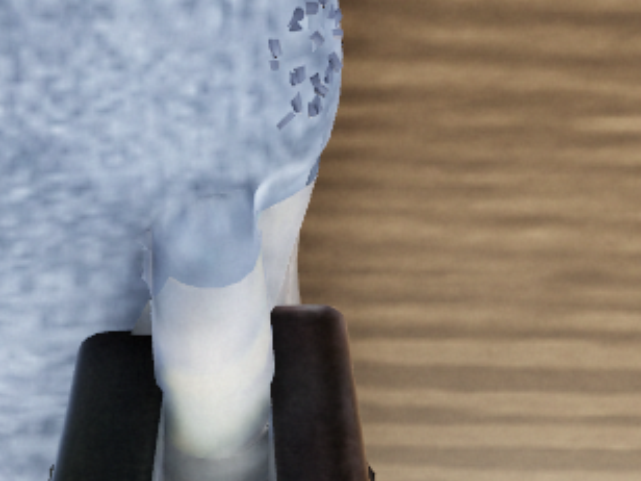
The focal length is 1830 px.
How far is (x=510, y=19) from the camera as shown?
6.26 inches

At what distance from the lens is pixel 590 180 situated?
16.7 centimetres

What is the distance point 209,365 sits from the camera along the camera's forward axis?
0.433 feet

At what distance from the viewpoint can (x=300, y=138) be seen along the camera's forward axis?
5.40 inches

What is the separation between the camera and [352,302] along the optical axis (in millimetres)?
172

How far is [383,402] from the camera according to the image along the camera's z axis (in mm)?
178

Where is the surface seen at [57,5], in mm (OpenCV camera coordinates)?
(-17, -16, 120)

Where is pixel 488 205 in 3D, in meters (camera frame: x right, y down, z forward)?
(0.015, -0.003, 0.168)

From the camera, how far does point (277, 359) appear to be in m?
0.139

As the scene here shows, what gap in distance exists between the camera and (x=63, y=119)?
0.126 m

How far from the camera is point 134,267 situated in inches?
5.46
